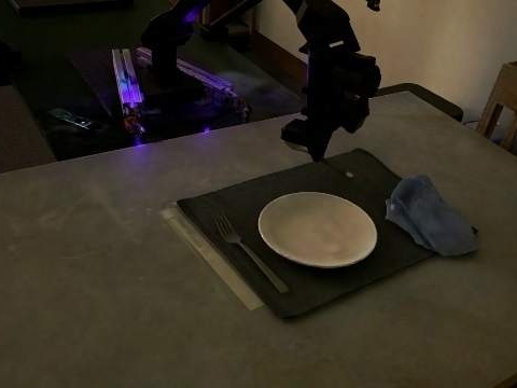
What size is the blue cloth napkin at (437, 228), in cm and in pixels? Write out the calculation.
Actual span ≈ 17.1 cm
Edge pixels: (396, 187), (463, 254)
Apparent span = √((463 - 396)² + (254 - 187)²) = 95 px
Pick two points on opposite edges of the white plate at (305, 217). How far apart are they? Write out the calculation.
Actual span ≈ 19.7 cm
Edge pixels: (258, 230), (376, 230)
Apparent span = 376 - 258 = 118 px
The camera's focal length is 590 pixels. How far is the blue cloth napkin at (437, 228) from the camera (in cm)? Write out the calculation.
Distance from the camera = focal length · actual span / apparent span = 590 · 17.1 / 95 = 106.2 cm
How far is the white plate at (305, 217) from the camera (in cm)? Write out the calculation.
Distance from the camera = focal length · actual span / apparent span = 590 · 19.7 / 118 = 98.5 cm
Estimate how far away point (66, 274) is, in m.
0.861
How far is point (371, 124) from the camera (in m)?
1.361
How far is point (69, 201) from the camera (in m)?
1.004
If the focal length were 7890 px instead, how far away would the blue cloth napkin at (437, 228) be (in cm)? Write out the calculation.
Distance from the camera = focal length · actual span / apparent span = 7890 · 17.1 / 95 = 1420.2 cm
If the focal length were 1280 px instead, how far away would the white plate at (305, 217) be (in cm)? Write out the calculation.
Distance from the camera = focal length · actual span / apparent span = 1280 · 19.7 / 118 = 213.7 cm
